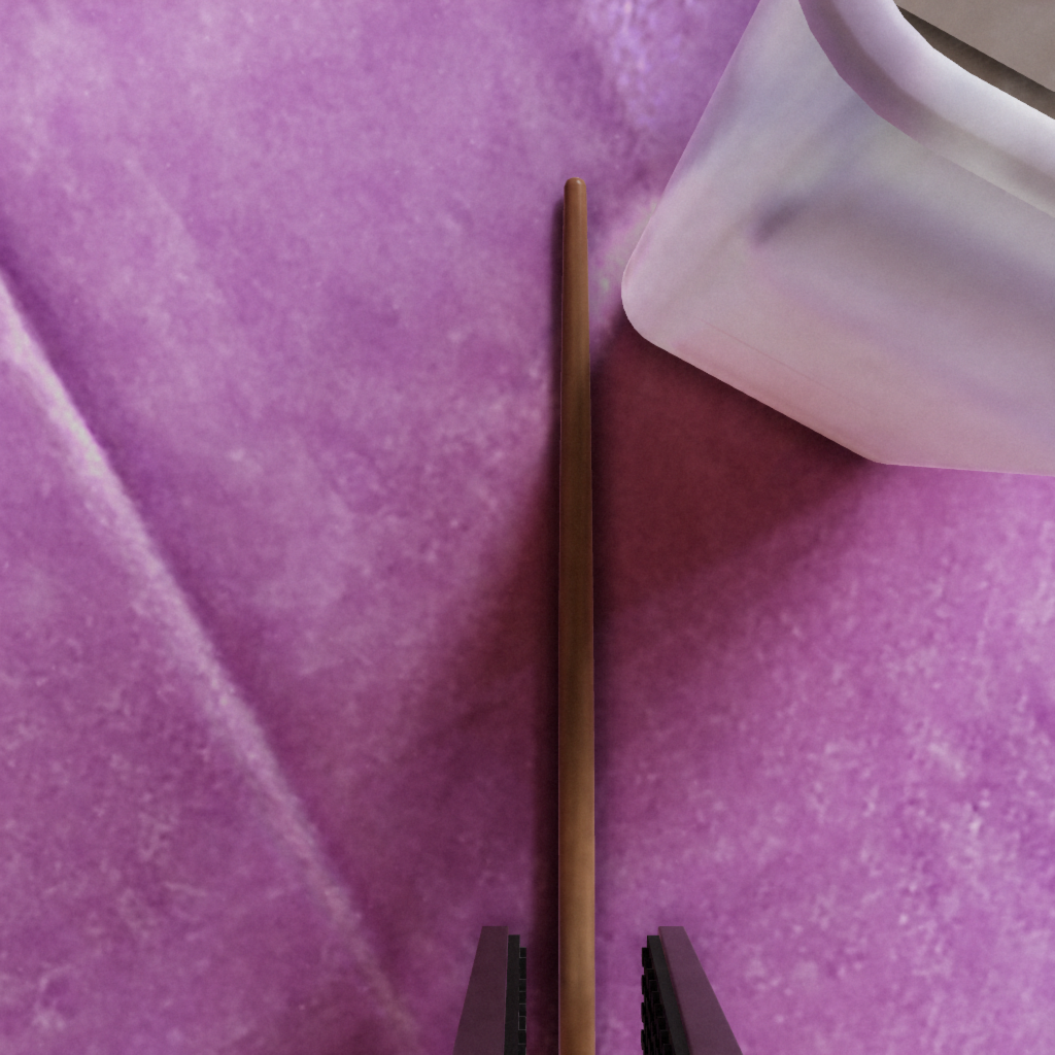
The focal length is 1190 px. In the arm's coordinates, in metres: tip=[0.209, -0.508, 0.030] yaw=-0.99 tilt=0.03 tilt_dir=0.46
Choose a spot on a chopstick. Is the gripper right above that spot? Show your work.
Chopstick: pixel (574, 471)
Going straight down, the gripper lands at: (579, 958)
Gap right in the image ~ -0.001 m
Gap up in the image ~ 0.088 m
Image right, in the arm's axes = (cos(yaw), sin(yaw)) = (cos(-0.99), sin(-0.99)) = (0.549, -0.836)
Image up, in the arm's axes = (-sin(yaw), cos(yaw)) = (0.836, 0.549)
Move = gap right * image right + gap up * image up = -0.001 * (0.549, -0.836) + 0.088 * (0.836, 0.549) = (0.073, 0.049) m
New position = tip + move = (0.209, -0.508) + (0.073, 0.049) = (0.282, -0.459) m
Distance to move = sqrt(0.073**2 + 0.049**2) = 0.088 m
Lined up (within 0.02 m)? 0.088 >= 0.02, so no
